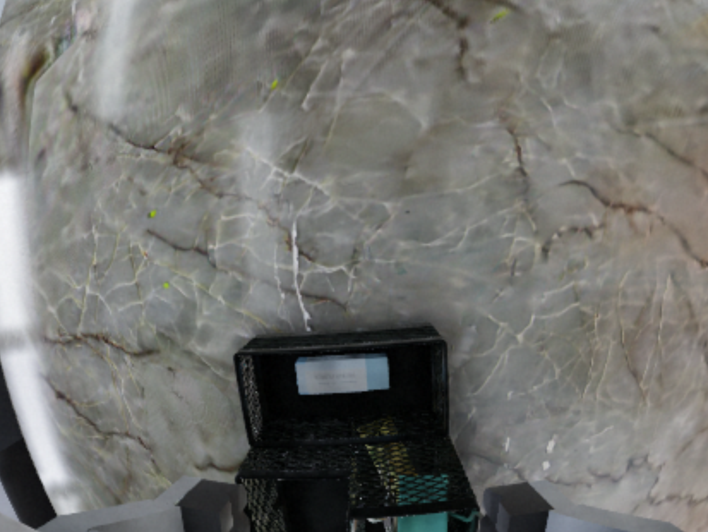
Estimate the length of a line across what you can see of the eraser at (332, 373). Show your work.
Real size ≈ 5.0 cm
Endpoints: (296, 376), (388, 370)
Apparent size = √((388 − 296)² + (376 − 370)²) = 92 px
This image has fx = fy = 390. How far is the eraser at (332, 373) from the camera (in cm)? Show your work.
Distance from the camera = focal length × real size ÷ apparent size = 390 × 5.0 ÷ 92 = 21.2 cm
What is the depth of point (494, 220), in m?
0.208
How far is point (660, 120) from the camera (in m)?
0.198
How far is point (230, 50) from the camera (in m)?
0.197
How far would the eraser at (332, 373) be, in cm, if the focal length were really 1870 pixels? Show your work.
Distance from the camera = focal length × real size ÷ apparent size = 1870 × 5.0 ÷ 92 = 101.6 cm
